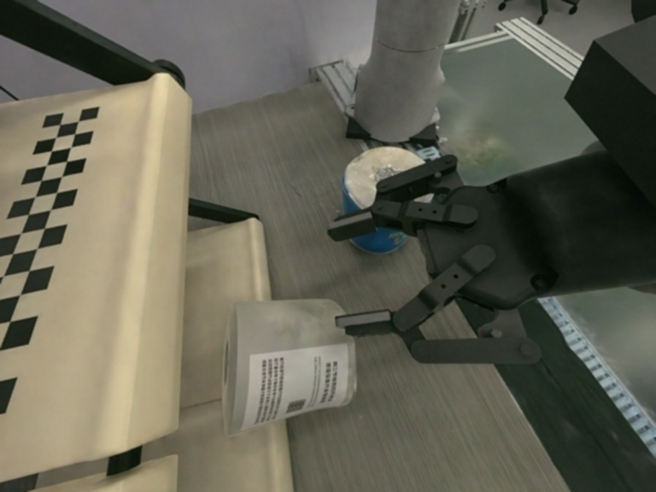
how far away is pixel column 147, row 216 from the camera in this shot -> That's 0.121 metres.
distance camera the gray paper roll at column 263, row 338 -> I'd estimate 0.191 metres.
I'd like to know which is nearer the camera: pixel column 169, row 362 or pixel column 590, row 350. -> Pretty sure it's pixel column 169, row 362.
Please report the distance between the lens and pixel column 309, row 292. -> 0.340 metres from the camera.
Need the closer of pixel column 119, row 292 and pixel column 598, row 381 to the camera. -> Pixel column 119, row 292 is closer to the camera.
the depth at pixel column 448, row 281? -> It's 0.134 metres away.
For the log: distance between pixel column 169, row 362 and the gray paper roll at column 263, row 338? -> Somewhere around 0.090 metres.
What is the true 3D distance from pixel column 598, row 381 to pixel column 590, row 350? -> Somewhere around 0.035 metres.
